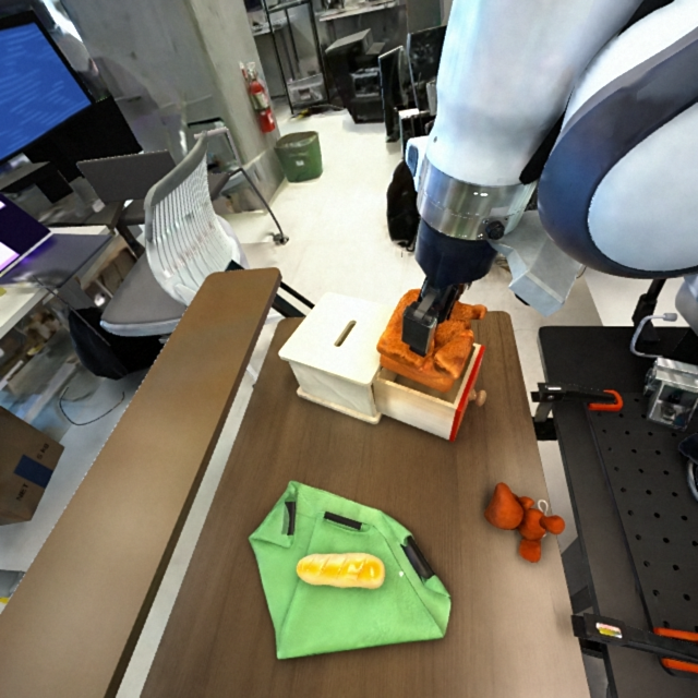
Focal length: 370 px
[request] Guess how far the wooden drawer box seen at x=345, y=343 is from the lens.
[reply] I'd say 21 in.
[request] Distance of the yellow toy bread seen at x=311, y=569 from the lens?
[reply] Maybe 16 in.
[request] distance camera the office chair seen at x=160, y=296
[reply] The depth is 52 in.
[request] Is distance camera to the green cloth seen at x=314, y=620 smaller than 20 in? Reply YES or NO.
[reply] YES
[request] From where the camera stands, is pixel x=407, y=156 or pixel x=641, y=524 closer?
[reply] Closer: pixel x=407, y=156
